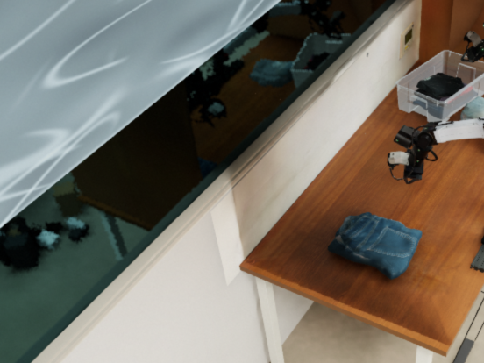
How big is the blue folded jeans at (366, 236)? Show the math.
Actual size ≈ 30.1 cm
Endpoints: (341, 225), (412, 257)
Size in pixels = √((412 - 341)² + (257 - 225)²) = 78 px
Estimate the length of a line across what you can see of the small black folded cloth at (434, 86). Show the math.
Actual size ≈ 19.6 cm
Endpoints: (418, 88), (461, 83)
Size in pixels = √((461 - 418)² + (88 - 83)²) = 43 px
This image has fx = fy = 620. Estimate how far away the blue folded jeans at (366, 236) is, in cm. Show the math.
Distance from the camera = focal length × actual size / size in pixels = 620 × 30.1 / 78 = 239.3 cm
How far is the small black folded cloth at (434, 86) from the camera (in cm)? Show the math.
Distance from the camera = focal length × actual size / size in pixels = 620 × 19.6 / 43 = 282.6 cm
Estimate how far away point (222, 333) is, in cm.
244.3
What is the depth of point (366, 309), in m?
2.134
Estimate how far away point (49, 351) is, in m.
1.714
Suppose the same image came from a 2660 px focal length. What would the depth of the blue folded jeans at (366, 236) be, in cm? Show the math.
Distance from the camera = focal length × actual size / size in pixels = 2660 × 30.1 / 78 = 1026.5 cm
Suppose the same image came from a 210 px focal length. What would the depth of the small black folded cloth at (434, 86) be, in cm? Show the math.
Distance from the camera = focal length × actual size / size in pixels = 210 × 19.6 / 43 = 95.7 cm
